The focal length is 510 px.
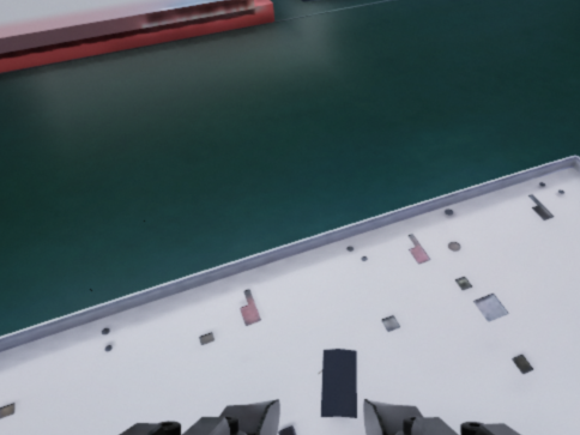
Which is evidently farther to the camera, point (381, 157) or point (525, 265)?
point (381, 157)

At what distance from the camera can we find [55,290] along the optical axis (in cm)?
37.8

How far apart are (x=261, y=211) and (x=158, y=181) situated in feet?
0.347

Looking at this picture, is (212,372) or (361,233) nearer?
(212,372)

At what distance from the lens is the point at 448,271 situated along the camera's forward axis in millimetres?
260

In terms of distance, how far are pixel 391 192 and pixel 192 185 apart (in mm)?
176

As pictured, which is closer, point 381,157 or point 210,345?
point 210,345

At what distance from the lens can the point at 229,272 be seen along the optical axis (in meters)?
0.263

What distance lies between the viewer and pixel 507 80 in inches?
22.13

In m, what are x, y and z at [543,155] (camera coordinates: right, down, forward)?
(0.235, -0.058, 0.458)

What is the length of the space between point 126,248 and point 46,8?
44.3 cm

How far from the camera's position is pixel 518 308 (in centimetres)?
24.2

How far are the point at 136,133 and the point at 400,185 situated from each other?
0.273 meters

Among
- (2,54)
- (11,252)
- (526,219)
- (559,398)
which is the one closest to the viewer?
(559,398)

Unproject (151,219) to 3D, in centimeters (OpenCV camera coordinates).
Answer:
(-11.4, 0.2, 42.8)

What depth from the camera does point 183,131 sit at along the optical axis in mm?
525

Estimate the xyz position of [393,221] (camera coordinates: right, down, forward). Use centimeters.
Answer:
(5.9, 0.2, 28.5)

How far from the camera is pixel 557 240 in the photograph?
27.2 cm

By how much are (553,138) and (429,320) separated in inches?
12.85

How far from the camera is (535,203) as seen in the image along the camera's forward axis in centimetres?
29.3

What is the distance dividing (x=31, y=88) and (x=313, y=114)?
0.335 meters

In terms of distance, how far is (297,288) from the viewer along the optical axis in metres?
0.257

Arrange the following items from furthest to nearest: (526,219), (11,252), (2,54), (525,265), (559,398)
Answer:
(2,54), (11,252), (526,219), (525,265), (559,398)
